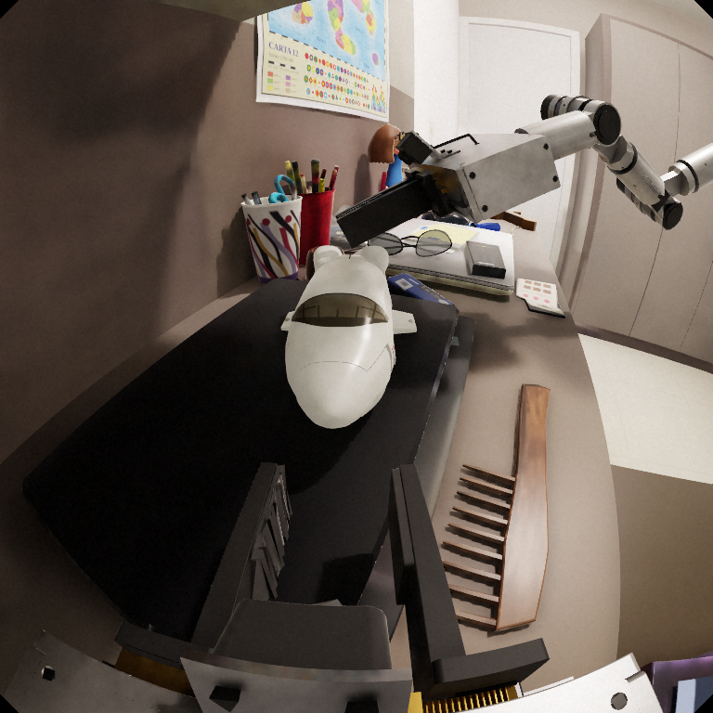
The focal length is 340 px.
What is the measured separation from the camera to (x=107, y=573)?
11.5cm

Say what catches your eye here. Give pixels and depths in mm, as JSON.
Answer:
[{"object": "black handheld gadget", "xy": [479, 264], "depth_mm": 436}, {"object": "sunglasses", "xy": [390, 242], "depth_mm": 499}, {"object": "wooden comb", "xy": [532, 507], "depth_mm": 174}]

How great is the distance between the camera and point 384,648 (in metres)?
0.033

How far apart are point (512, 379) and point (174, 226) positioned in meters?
0.399

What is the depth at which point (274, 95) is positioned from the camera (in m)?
0.400

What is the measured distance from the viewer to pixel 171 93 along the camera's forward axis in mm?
256

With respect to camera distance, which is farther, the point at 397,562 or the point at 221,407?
the point at 221,407

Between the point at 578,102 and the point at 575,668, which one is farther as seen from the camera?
the point at 578,102

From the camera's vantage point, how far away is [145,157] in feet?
0.871

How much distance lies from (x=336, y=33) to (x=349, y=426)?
0.743 metres

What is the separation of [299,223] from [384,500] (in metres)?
0.388

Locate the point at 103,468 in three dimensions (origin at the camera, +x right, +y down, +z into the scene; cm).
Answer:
(-16.6, 7.4, 17.1)

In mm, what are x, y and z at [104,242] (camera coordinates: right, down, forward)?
(-250, -113, 257)

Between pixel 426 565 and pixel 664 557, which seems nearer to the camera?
pixel 426 565

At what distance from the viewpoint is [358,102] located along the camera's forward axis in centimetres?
63.0

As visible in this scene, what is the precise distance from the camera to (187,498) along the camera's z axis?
16.2 cm

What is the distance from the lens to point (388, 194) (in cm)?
25.8

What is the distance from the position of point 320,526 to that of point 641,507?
223 mm
